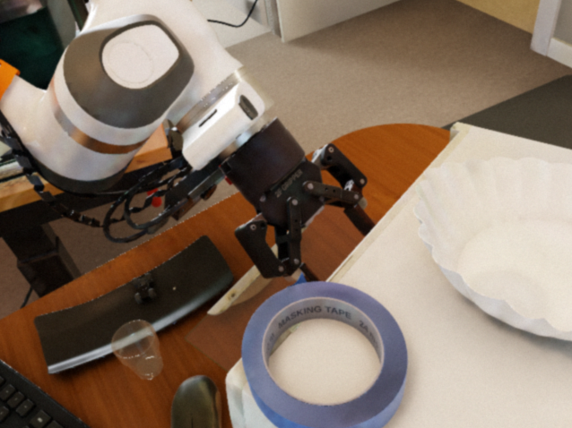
3D distance between the white fluted container at 558,223 and the dark computer mouse at 192,409 = 38cm.
3D distance between pixel 148,317 and the blue tape roll at 322,423 = 41cm.
3D distance between the black curved slab at 171,284 and the clear cup at 141,340 = 11cm.
